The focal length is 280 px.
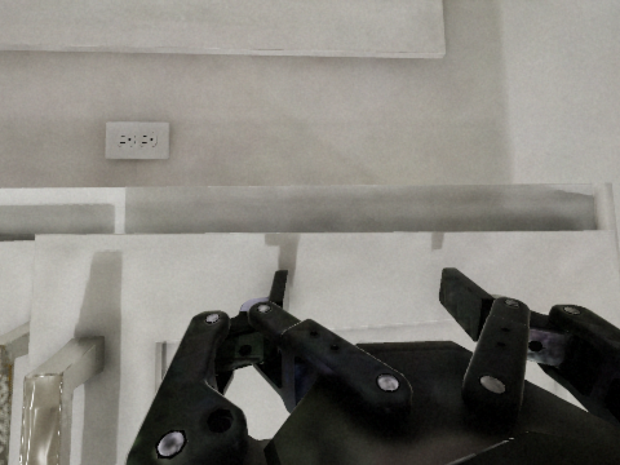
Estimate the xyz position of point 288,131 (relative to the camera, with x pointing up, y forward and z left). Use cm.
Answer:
(19.6, 53.2, 4.2)

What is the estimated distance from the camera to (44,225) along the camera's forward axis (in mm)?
206

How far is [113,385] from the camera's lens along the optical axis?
0.460ft

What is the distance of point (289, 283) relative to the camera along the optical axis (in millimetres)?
161

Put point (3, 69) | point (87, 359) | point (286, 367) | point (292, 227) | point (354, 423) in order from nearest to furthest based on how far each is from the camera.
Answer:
point (354, 423), point (286, 367), point (87, 359), point (292, 227), point (3, 69)

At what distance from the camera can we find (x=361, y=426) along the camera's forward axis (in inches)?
2.53

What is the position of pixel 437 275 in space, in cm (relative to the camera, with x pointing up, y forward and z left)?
(-2.8, 17.9, -8.2)

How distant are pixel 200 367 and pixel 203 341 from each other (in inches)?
0.47

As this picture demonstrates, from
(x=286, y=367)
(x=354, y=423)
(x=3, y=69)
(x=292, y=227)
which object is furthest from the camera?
(x=3, y=69)

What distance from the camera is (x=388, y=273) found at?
17.3 centimetres

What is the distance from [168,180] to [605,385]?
1.879 ft

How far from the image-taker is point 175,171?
51.4 centimetres

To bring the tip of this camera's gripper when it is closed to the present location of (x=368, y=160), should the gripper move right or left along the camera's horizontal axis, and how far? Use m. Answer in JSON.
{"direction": "right", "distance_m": 0.083}

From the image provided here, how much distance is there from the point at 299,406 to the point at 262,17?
0.656 metres

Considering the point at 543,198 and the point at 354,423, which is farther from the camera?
the point at 543,198

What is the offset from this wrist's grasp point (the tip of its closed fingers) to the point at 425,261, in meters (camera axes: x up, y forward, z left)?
(0.007, 0.009, -0.044)

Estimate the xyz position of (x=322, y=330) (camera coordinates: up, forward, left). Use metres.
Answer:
(-0.031, 0.089, -0.004)

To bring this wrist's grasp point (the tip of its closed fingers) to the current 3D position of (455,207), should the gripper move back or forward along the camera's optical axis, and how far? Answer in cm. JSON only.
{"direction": "forward", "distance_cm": 5.7}

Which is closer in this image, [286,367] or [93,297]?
[286,367]

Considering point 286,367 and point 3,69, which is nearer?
point 286,367

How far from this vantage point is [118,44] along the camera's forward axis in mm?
511

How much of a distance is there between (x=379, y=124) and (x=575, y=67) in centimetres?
44.2

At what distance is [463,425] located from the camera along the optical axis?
0.064 metres

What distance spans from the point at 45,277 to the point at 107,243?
1.25 inches

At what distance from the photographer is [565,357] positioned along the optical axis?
0.344 ft

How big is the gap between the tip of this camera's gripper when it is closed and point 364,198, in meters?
0.076

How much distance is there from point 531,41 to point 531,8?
7.6 centimetres
